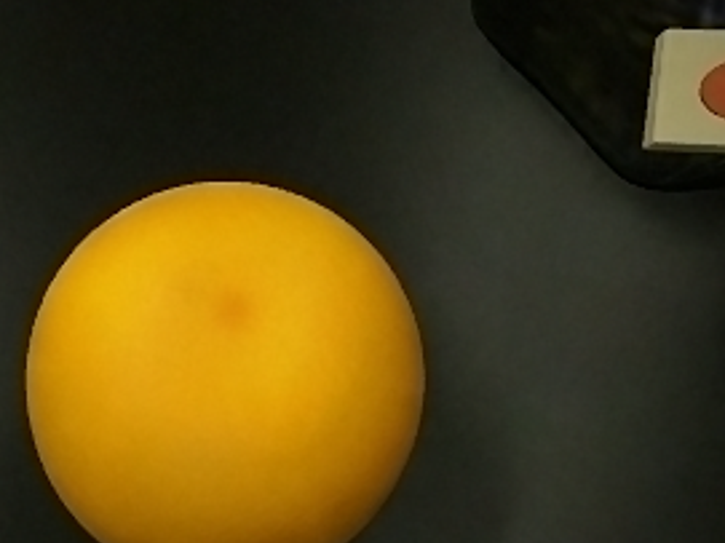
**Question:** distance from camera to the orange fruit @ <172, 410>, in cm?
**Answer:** 20.3 centimetres

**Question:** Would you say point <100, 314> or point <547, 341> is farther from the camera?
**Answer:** point <547, 341>

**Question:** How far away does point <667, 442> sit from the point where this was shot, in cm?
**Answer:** 27.2 centimetres

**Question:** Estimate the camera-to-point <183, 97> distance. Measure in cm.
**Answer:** 29.9 centimetres

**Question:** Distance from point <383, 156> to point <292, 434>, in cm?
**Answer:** 11.1 centimetres

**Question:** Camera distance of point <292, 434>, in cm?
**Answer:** 20.4 centimetres

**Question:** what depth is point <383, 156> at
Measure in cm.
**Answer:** 29.9 centimetres

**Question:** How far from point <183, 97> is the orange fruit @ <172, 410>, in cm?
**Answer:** 11.8 centimetres

